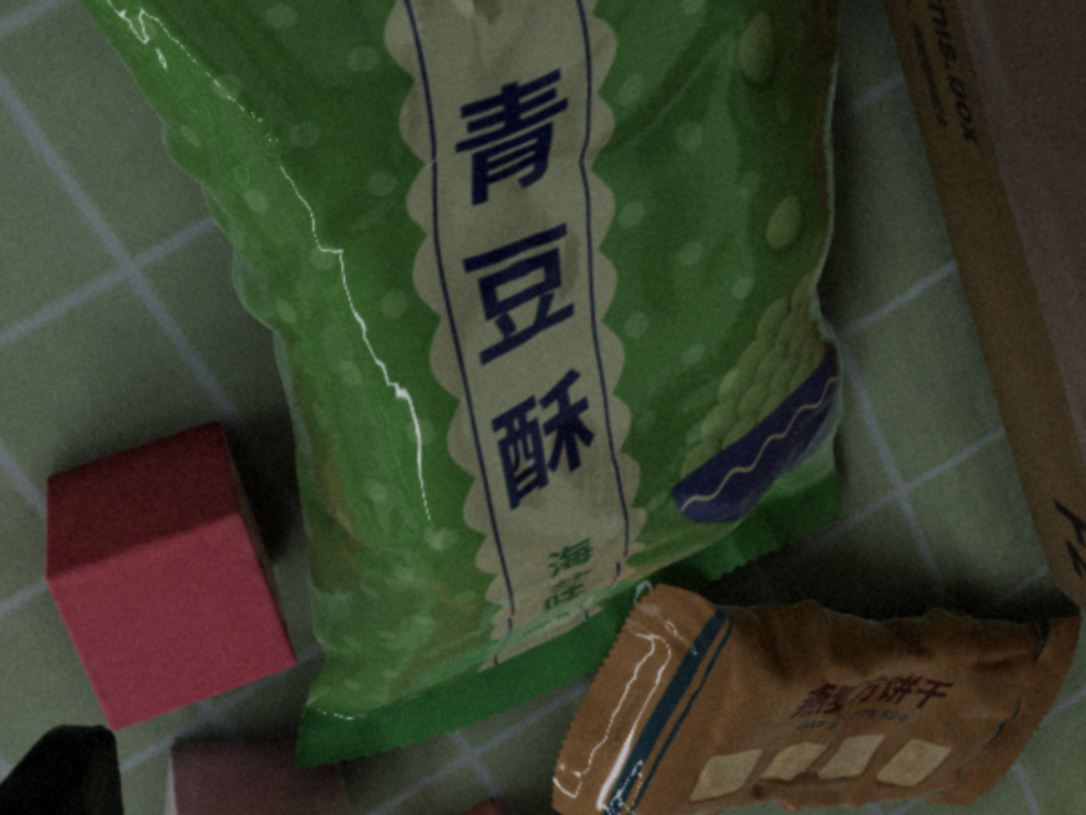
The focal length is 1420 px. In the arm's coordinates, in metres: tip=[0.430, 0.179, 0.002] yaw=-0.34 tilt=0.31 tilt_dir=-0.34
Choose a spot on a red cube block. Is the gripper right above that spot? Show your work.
Red cube block: at (177, 557)
Going straight down, the gripper lands at: (441, 465)
Gap right in the image ~ -0.039 m
Gap up in the image ~ -0.033 m
Image right, in the arm's axes = (cos(yaw), sin(yaw)) = (cos(-0.34), sin(-0.34)) = (0.943, -0.333)
Image up, in the arm's axes = (-sin(yaw), cos(yaw)) = (0.333, 0.943)
Move = gap right * image right + gap up * image up = -0.039 * (0.943, -0.333) + (-0.033) * (0.333, 0.943) = (-0.048, -0.018) m
New position = tip + move = (0.430, 0.179) + (-0.048, -0.018) = (0.382, 0.161) m
Distance to move = sqrt((-0.048)**2 + (-0.018)**2) = 0.051 m
Lined up (within 0.02 m)? 0.051 >= 0.02, so no
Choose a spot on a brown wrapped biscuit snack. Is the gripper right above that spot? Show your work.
Brown wrapped biscuit snack: at (871, 718)
Going straight down, the gripper lands at: (441, 465)
Gap right in the image ~ 0.114 m
Gap up in the image ~ -0.118 m
Image right, in the arm's axes = (cos(yaw), sin(yaw)) = (cos(-0.34), sin(-0.34)) = (0.943, -0.333)
Image up, in the arm's axes = (-sin(yaw), cos(yaw)) = (0.333, 0.943)
Move = gap right * image right + gap up * image up = 0.114 * (0.943, -0.333) + (-0.118) * (0.333, 0.943) = (0.068, -0.149) m
New position = tip + move = (0.430, 0.179) + (0.068, -0.149) = (0.498, 0.030) m
Distance to move = sqrt(0.068**2 + (-0.149)**2) = 0.164 m
Lined up (within 0.02 m)? 0.164 >= 0.02, so no
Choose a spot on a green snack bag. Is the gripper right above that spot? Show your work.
Green snack bag: at (425, 165)
Going straight down, the gripper lands at: (441, 465)
Gap right in the image ~ 0.000 m
Gap up in the image ~ 0.046 m
Image right, in the arm's axes = (cos(yaw), sin(yaw)) = (cos(-0.34), sin(-0.34)) = (0.943, -0.333)
Image up, in the arm's axes = (-sin(yaw), cos(yaw)) = (0.333, 0.943)
Move = gap right * image right + gap up * image up = 0.000 * (0.943, -0.333) + 0.046 * (0.333, 0.943) = (0.015, 0.043) m
New position = tip + move = (0.430, 0.179) + (0.015, 0.043) = (0.445, 0.222) m
Distance to move = sqrt(0.015**2 + 0.043**2) = 0.046 m
Lined up (within 0.02 m)? 0.046 >= 0.02, so no
